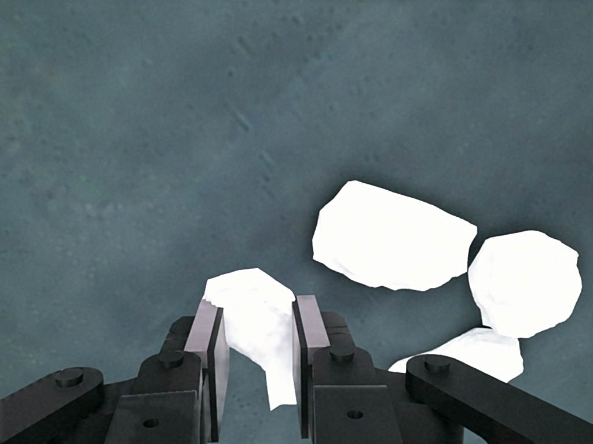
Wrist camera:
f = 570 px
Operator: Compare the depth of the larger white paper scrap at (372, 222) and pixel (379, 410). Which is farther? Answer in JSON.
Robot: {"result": "larger white paper scrap at (372, 222)"}
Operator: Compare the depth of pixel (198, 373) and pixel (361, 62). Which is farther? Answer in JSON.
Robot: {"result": "pixel (361, 62)"}
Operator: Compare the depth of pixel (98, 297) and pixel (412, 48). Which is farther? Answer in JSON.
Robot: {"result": "pixel (98, 297)"}
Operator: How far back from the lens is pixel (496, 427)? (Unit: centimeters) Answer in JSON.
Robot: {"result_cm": 9.2}
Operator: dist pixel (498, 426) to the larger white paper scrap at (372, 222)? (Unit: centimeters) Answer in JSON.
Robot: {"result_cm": 9.5}
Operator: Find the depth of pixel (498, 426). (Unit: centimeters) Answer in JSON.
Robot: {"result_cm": 9.2}
